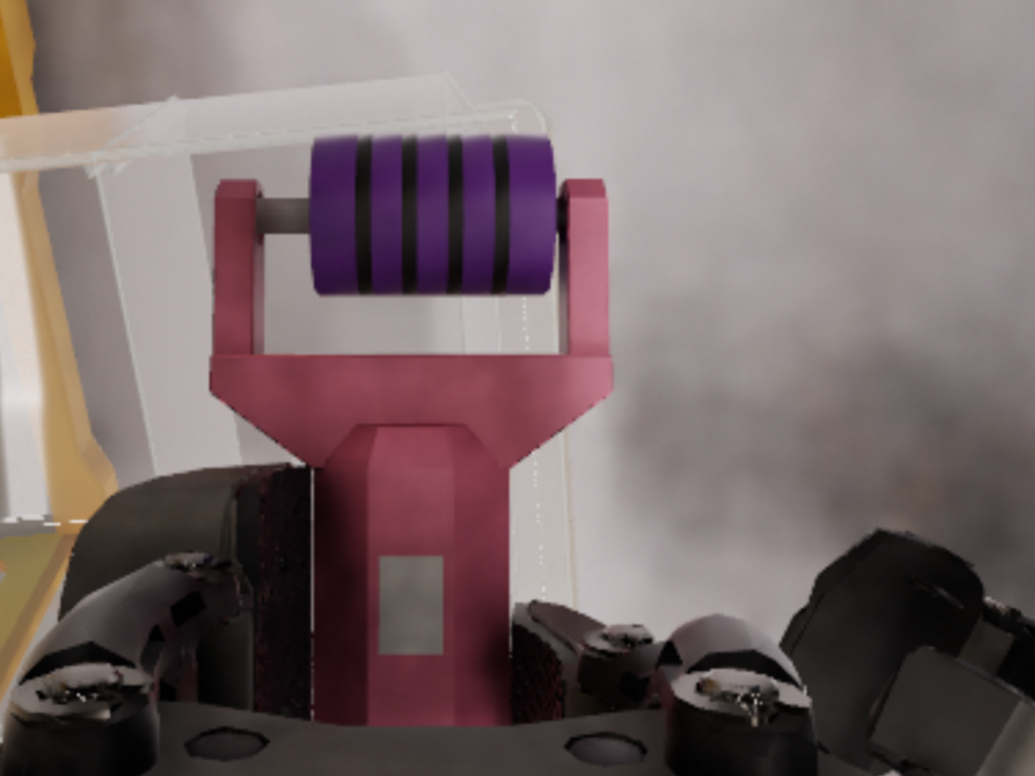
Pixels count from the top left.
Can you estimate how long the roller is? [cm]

4.2 cm

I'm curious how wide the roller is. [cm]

2.2 cm

